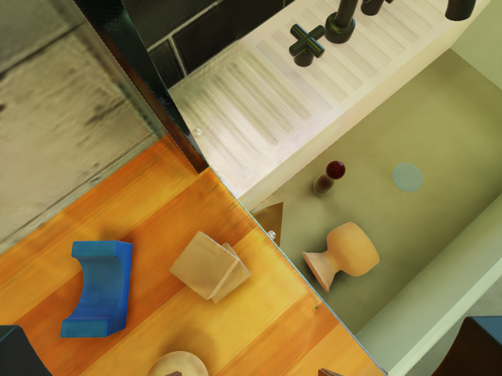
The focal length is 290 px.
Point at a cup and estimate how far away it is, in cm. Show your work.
Position in the image: (344, 243)
Edges: (313, 273), (369, 238)
Size in pixels = √((369 − 313)² + (273 − 238)²) = 66 px
Actual size ≈ 6.0 cm
Depth = focal length × actual size ÷ size in pixels = 290 × 6.0 ÷ 66 = 26.4 cm
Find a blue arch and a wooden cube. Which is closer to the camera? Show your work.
Blue arch: pixel (115, 258), depth ≈ 20.1 cm
Wooden cube: pixel (208, 274), depth ≈ 17.5 cm
Depths: 17.5 < 20.1
Closer: wooden cube
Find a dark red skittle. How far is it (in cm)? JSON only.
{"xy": [336, 169], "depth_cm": 25.7}
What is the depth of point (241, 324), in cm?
21.0
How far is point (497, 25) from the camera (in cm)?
31.3
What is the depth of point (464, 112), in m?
0.346
